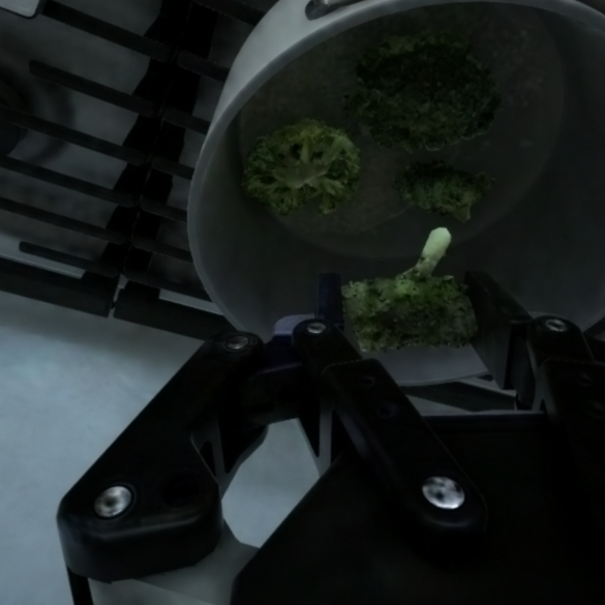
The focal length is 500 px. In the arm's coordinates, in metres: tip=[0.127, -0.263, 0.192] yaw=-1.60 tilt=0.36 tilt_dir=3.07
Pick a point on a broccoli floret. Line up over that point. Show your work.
Broccoli floret: pixel (426, 193)
Spot straight below the gripper: (366, 117)
Offset right in the image ≈ 0.034 m
Offset up in the image ≈ -0.037 m
Image right, in the arm's axes = (cos(yaw), sin(yaw)) = (cos(-1.60), sin(-1.60)) = (-0.029, -1.000)
Image up, in the arm's axes = (-sin(yaw), cos(yaw)) = (1.000, -0.029)
Move = offset right × image right + offset up × image up = 0.034 × (-0.029, -1.000) + (-0.037) × (1.000, -0.029) = (-0.038, -0.033) m
Goal = tip + move = (0.127, -0.263) + (-0.038, -0.033) = (0.089, -0.296) m
Distance to move = √((-0.038)² + (-0.033)²) = 0.050 m
Already lined up (within 0.02 m)? 0.050 ≥ 0.02, so no
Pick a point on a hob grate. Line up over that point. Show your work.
Hob grate: pixel (205, 325)
Spot straight below the gripper: (366, 117)
Offset right in the image ≈ -0.117 m
Offset up in the image ≈ -0.193 m
Image right, in the arm's axes = (cos(yaw), sin(yaw)) = (cos(-1.60), sin(-1.60)) = (-0.029, -1.000)
Image up, in the arm's axes = (-sin(yaw), cos(yaw)) = (1.000, -0.029)
Move = offset right × image right + offset up × image up = -0.117 × (-0.029, -1.000) + (-0.193) × (1.000, -0.029) = (-0.190, 0.123) m
Goal = tip + move = (0.127, -0.263) + (-0.190, 0.123) = (-0.063, -0.140) m
Distance to move = √((-0.190)² + 0.123²) = 0.226 m
Already lined up (within 0.02 m)? 0.226 ≥ 0.02, so no
